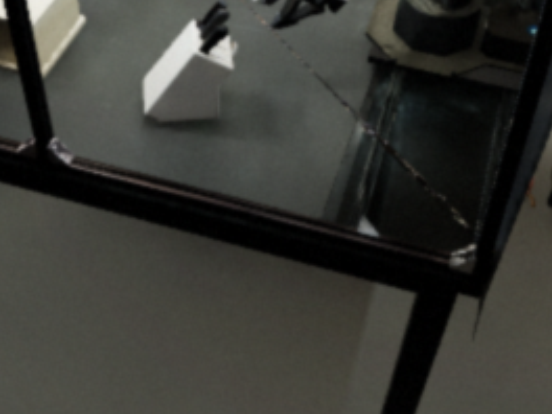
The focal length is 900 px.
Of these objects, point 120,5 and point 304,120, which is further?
point 120,5

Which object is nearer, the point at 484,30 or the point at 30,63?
the point at 30,63

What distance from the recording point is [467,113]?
1.351 metres

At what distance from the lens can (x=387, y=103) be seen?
1.329 metres

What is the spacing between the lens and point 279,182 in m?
1.248

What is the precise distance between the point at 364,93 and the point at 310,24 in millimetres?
178

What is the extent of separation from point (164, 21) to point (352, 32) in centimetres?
30.6

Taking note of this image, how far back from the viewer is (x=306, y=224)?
3.878 ft

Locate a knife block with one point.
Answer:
(195, 82)

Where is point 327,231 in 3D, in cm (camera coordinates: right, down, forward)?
(6.6, 3.0, 117.7)

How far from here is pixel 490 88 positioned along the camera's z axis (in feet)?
4.475

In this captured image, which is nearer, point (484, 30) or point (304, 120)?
point (304, 120)

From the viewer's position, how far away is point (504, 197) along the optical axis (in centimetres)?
103.8

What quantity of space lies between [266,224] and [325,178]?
11.7 cm

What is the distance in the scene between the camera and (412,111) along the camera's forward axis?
134.9cm

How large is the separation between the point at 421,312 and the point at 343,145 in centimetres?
25.7

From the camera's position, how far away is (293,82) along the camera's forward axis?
1.374 m

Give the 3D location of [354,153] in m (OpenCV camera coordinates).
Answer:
(0.112, -0.077, 1.290)
